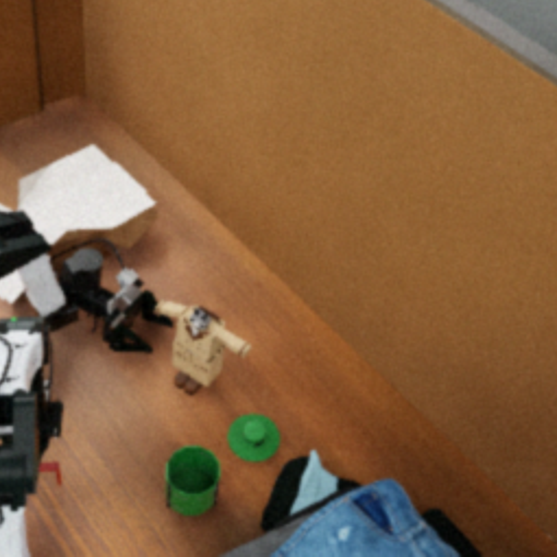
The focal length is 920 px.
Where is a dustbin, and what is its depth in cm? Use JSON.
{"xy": [197, 494], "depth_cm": 148.8}
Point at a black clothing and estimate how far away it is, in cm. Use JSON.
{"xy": [289, 477], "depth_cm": 158.7}
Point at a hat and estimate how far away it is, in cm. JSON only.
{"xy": [256, 429], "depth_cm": 163.9}
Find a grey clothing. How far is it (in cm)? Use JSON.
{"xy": [254, 547], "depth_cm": 147.8}
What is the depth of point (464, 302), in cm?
151.0
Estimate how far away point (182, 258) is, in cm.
194.5
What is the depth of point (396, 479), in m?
1.633
